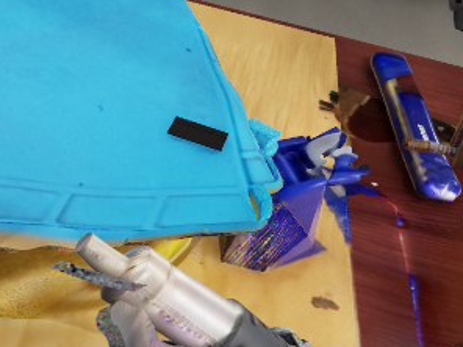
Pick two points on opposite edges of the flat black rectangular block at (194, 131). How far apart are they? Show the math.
True size ≈ 3.8 cm
Opposite edges: (172, 124), (225, 142)
Size in pixels = √((225 − 172)² + (142 − 124)²) = 56 px
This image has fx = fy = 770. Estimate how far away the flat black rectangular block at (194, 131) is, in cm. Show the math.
Depth = focal length × true size / size in pixels = 770 × 3.8 / 56 = 52.2 cm
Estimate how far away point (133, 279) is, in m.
0.26
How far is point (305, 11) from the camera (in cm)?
241.2
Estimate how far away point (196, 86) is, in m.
0.57
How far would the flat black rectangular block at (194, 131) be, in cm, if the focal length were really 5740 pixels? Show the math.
Depth = focal length × true size / size in pixels = 5740 × 3.8 / 56 = 389.5 cm
